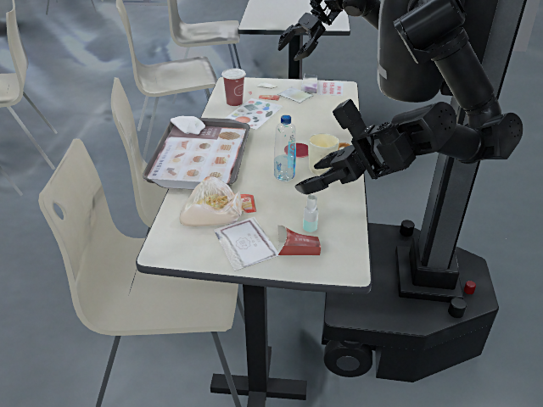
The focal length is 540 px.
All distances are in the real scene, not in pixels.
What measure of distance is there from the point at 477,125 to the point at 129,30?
91.64 inches

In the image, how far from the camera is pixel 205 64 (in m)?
3.227

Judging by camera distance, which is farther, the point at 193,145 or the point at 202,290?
the point at 193,145

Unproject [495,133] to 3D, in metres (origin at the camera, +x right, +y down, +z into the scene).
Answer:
(0.499, -0.156, 1.203)

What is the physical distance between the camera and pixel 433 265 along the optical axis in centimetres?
185.4

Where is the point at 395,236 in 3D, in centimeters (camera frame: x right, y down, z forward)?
(49.9, 13.1, 216.5)

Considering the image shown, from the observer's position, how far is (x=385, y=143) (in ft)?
3.550

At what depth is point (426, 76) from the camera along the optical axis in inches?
55.26

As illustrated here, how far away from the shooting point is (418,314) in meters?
1.835

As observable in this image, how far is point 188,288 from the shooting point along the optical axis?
5.632 ft

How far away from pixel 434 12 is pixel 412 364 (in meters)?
1.187

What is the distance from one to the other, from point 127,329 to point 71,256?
0.275 meters

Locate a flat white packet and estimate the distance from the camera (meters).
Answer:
(248,234), 1.456 meters

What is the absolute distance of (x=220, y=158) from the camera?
1766 millimetres

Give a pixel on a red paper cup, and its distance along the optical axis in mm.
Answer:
(237, 92), 2048 mm

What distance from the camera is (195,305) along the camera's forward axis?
1.652 metres

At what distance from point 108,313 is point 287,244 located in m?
0.651

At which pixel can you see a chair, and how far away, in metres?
[175,83], 3.038 metres

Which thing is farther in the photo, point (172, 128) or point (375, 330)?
point (172, 128)

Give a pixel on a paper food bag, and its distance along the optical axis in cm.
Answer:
(198, 209), 146.7 cm

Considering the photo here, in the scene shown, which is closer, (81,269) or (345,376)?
(81,269)
